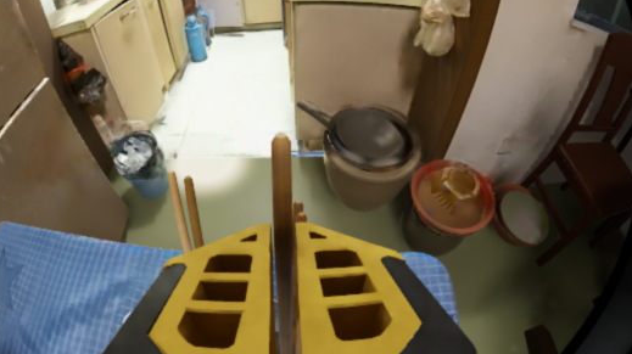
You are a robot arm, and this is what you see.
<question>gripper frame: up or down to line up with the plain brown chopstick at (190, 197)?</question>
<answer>down</answer>
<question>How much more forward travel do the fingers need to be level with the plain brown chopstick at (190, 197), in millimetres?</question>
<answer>56 millimetres</answer>
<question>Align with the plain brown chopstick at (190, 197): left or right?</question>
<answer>left</answer>
